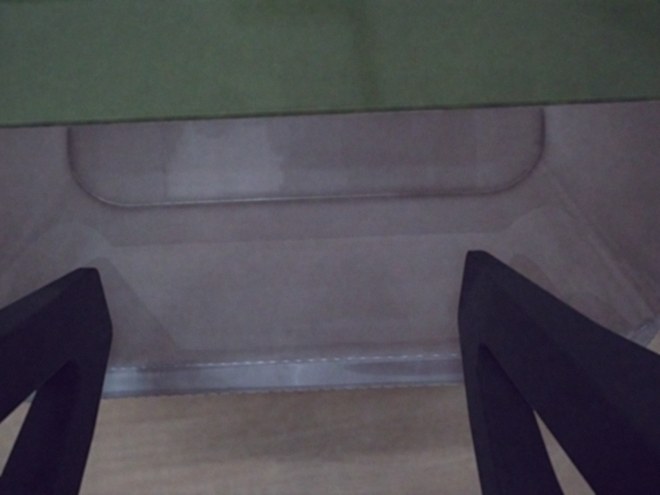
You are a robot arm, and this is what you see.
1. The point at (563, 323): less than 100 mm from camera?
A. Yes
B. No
A. Yes
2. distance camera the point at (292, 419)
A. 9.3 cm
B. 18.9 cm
B. 18.9 cm
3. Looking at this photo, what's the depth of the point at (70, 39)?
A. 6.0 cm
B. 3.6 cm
A. 6.0 cm
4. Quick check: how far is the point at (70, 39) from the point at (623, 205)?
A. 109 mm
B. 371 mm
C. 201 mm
A. 109 mm
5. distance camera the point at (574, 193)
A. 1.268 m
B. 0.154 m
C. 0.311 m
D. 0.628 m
B. 0.154 m
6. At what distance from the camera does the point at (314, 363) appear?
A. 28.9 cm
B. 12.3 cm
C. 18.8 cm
B. 12.3 cm
